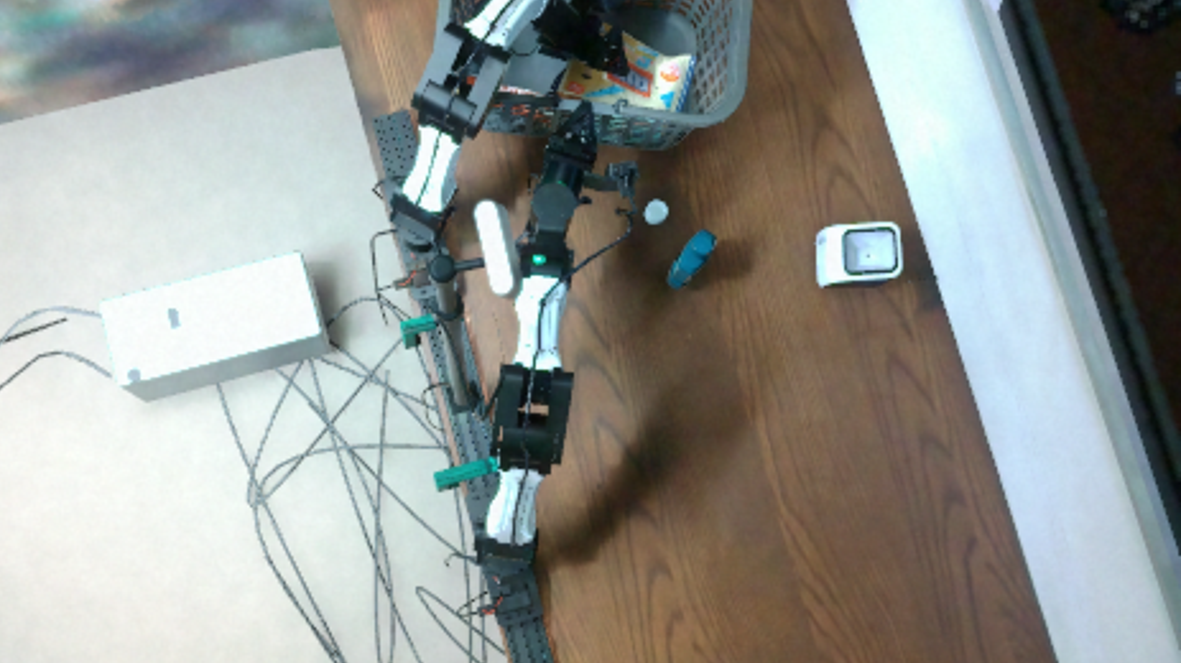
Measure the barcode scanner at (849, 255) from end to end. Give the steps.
Real size: about 12.5 cm
Opposite edges: (816, 255), (899, 255)
Size in pixels = 899 - 816 = 83 px
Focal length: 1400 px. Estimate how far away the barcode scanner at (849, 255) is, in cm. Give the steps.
Distance = focal length * real size / size in pixels = 1400 * 12.5 / 83 = 210.8 cm
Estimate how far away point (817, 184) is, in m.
2.217
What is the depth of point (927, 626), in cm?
210.3
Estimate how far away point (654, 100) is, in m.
2.150
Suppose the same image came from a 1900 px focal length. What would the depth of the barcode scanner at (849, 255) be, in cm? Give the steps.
Distance = focal length * real size / size in pixels = 1900 * 12.5 / 83 = 286.1 cm
